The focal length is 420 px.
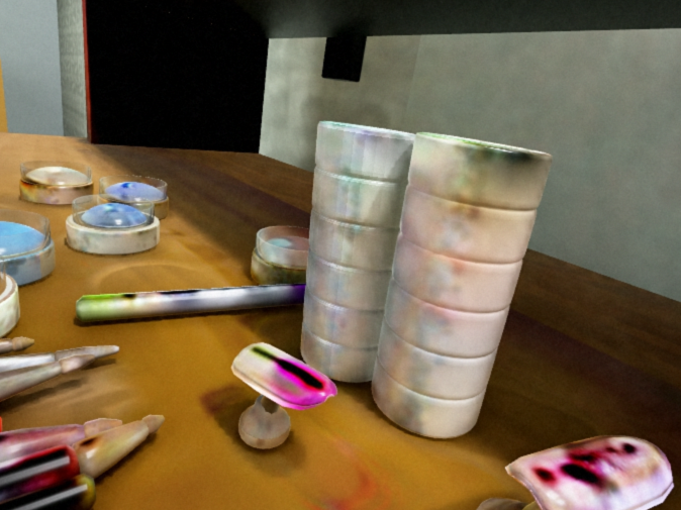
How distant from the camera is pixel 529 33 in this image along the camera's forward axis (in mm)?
334

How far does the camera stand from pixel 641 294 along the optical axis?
250 mm

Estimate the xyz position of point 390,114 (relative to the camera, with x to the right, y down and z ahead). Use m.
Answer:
(0.054, -0.153, 0.455)

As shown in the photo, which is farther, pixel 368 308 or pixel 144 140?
pixel 144 140

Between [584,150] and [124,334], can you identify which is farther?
[584,150]

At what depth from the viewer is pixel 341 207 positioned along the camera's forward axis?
108 millimetres

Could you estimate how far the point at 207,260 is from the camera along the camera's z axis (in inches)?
7.74

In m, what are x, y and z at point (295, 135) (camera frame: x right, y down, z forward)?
(-0.065, -0.170, 0.595)

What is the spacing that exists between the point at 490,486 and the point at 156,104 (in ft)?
1.647

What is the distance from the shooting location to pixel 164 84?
0.472m

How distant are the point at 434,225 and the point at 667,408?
0.374 ft

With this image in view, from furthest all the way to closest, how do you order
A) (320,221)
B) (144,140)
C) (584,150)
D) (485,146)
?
(144,140) > (584,150) > (320,221) > (485,146)

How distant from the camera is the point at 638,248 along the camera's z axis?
29.4 cm

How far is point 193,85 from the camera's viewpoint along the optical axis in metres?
0.493

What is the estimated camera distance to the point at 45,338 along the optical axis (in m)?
0.122

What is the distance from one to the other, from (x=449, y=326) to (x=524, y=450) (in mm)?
44

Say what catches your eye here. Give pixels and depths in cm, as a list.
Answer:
- whitish ribbed cylinder (452, 326): 9.7 cm
- white magenta nail (300, 381): 8.6 cm

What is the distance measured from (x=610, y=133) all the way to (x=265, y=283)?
0.895ft
